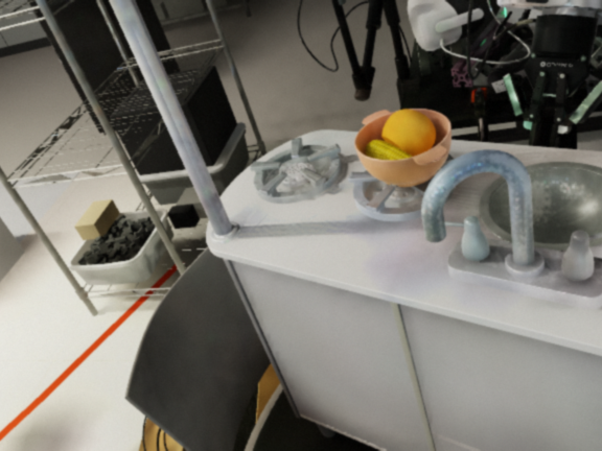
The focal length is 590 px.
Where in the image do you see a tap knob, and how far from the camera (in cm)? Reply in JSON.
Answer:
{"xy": [477, 240], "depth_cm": 61.0}

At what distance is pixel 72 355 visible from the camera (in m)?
2.073

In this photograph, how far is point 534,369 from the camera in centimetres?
60.2

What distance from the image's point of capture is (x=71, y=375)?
199.4 centimetres

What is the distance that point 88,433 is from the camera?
1.771 meters

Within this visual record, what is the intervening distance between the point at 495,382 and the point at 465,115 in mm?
636

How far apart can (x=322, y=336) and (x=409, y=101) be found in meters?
0.651

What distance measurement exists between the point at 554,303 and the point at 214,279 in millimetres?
554

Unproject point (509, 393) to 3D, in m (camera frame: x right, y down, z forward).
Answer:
(0.227, 0.182, 0.650)

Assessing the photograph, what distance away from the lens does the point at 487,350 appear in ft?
2.044

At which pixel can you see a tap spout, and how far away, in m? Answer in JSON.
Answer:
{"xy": [524, 196], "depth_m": 0.543}

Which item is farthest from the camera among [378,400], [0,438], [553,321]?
[0,438]

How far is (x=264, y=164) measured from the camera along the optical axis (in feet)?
2.900

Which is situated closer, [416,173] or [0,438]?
[416,173]

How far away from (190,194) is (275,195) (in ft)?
5.097

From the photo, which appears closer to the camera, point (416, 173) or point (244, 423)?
point (416, 173)

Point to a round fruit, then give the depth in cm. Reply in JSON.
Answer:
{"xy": [417, 132], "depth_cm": 72.6}

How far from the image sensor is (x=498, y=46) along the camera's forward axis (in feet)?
4.250

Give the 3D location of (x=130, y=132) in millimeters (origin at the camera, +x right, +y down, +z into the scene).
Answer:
(-655, -359, 2259)

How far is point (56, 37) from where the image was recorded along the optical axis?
147.5 cm
